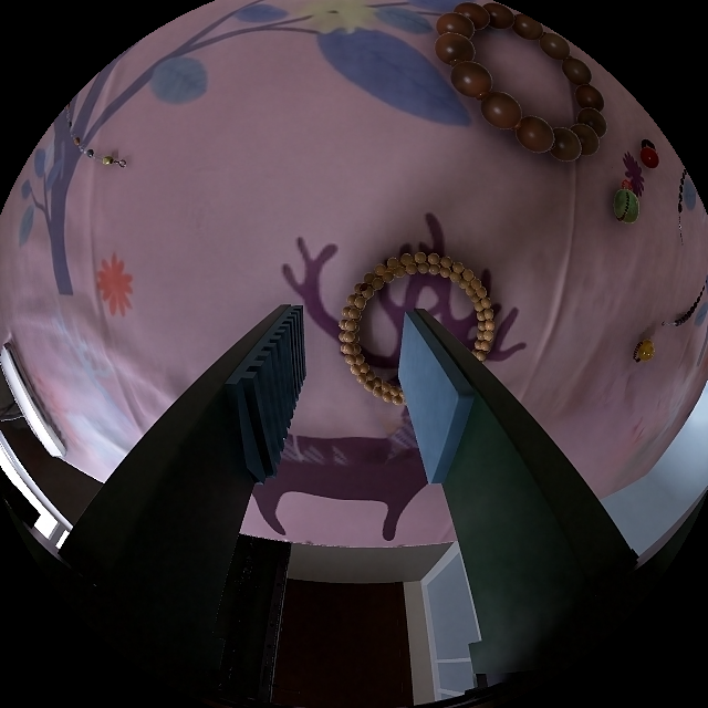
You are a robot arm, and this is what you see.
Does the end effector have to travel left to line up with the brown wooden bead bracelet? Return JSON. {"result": false}
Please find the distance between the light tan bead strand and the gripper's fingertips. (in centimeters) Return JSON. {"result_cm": 4.1}
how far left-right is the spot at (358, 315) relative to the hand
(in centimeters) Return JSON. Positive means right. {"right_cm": 0.3}
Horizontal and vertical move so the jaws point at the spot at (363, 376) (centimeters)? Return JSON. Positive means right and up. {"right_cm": 0.5, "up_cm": -2.1}
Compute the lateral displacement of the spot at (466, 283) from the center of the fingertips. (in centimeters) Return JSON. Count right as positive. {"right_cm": 4.3}
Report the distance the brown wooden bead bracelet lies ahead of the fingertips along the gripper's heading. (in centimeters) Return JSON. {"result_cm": 1.0}
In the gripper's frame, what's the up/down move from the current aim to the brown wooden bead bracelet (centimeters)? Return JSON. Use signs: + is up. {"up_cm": 8.7}
